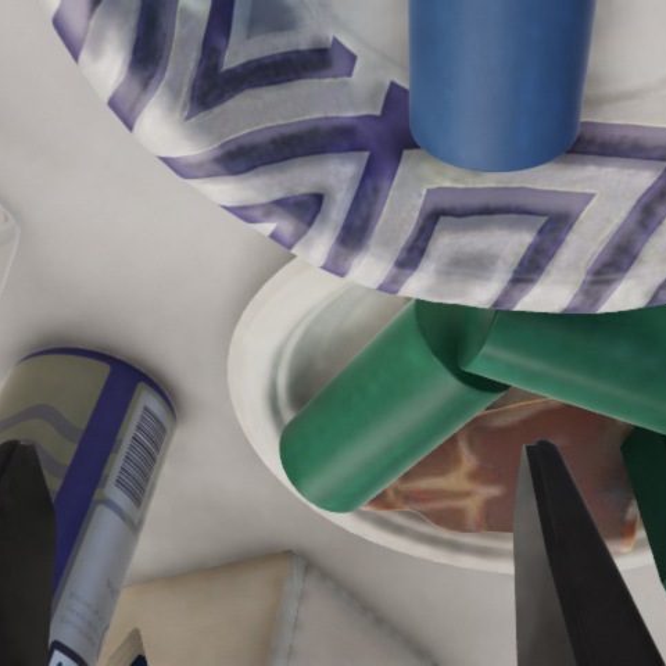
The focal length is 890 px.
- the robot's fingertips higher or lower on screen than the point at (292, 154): Lower.
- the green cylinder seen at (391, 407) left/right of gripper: Right.
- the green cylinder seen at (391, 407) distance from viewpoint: 0.20m.
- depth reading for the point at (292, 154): 0.15m.
